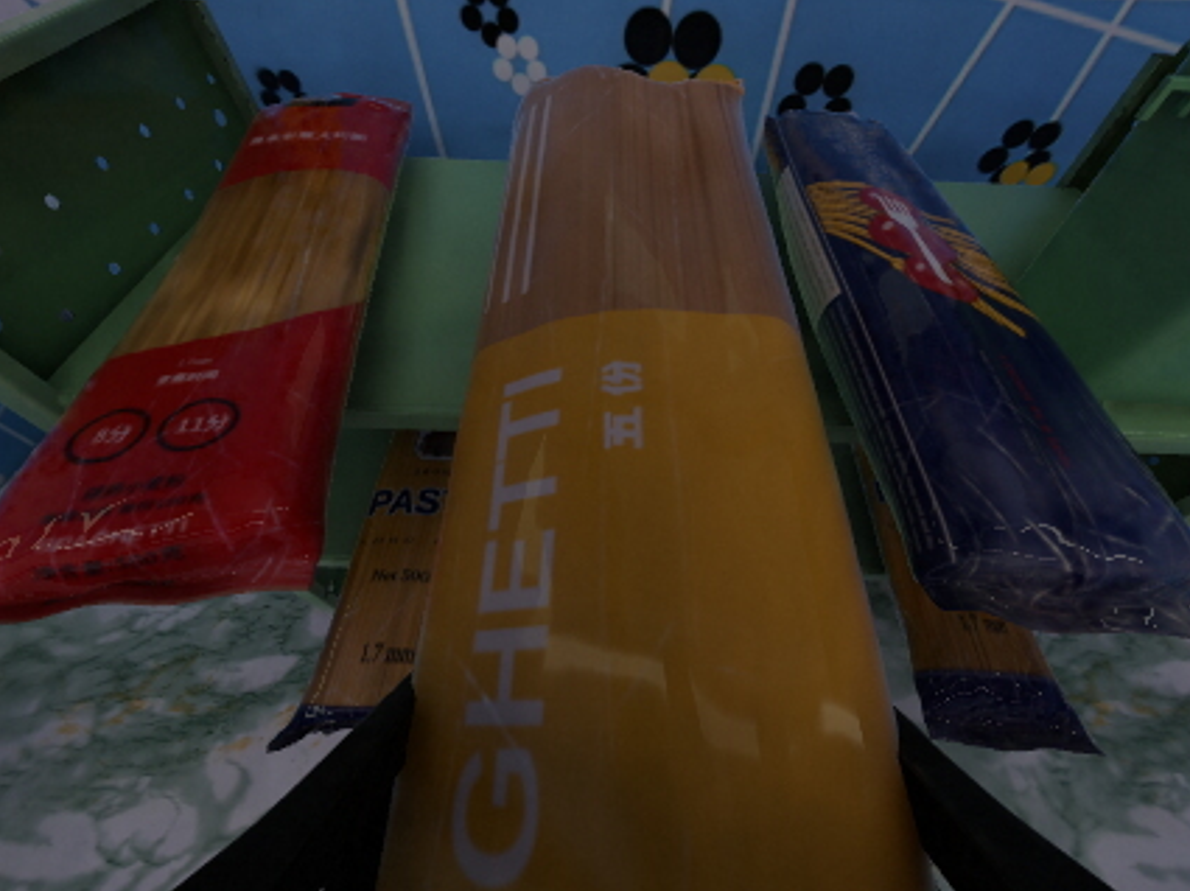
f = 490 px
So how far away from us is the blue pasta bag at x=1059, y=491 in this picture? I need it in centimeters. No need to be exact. About 12 centimeters.
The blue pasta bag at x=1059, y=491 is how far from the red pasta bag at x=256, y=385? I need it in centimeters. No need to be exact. About 22 centimeters.
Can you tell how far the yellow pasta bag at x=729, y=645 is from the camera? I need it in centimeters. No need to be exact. About 7 centimeters.
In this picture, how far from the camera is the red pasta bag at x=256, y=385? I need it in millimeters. About 147 millimeters.
